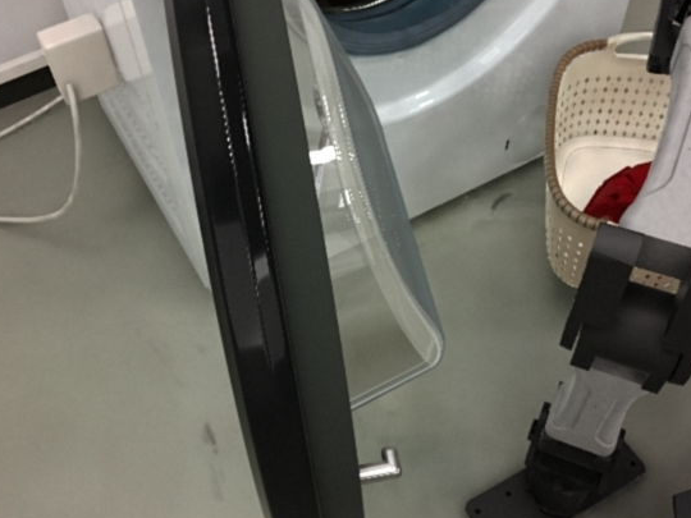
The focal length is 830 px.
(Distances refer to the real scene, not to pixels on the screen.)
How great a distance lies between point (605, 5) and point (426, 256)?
0.385 meters

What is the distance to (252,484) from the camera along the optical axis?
3.121ft

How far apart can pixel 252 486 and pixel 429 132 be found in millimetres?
475

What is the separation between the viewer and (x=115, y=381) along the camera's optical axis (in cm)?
103.8

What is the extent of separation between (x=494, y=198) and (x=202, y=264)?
436 millimetres

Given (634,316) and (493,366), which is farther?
(493,366)

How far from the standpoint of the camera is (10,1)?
1.245 metres

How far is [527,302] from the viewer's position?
1.090 metres

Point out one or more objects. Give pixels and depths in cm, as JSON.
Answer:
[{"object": "cord", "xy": [71, 202], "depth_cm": 106.1}, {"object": "washing machine door", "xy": [302, 329], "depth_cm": 35.7}]

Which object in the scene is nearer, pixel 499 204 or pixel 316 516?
pixel 316 516

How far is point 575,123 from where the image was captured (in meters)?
1.099

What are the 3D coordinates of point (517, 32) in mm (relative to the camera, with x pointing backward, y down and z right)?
(-990, -267, 203)

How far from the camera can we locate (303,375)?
36.4 cm

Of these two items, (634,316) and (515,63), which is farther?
(515,63)

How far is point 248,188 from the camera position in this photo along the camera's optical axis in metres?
0.340

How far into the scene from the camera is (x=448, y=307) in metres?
1.089

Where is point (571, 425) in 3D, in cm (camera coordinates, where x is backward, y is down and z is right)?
(-76.9, 15.3, 20.7)

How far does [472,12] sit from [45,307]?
671mm
